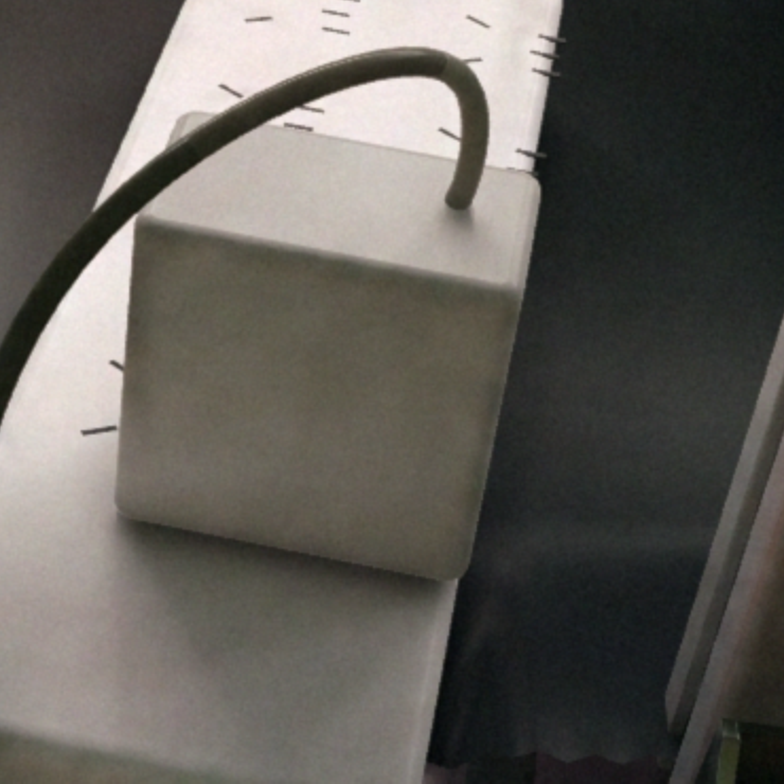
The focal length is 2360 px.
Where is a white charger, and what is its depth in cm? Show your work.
Location: (357, 361)
Edges: (271, 546), (352, 140)
Size in the image = sqrt((352 - 271)**2 + (546 - 140)**2) = 414 px
True size ~ 5.9 cm
Depth = focal length * true size / size in the image = 2360 * 5.9 / 414 = 33.6 cm
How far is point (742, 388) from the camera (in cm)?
42.8
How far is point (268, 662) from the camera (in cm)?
32.3
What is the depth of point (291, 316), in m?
0.31
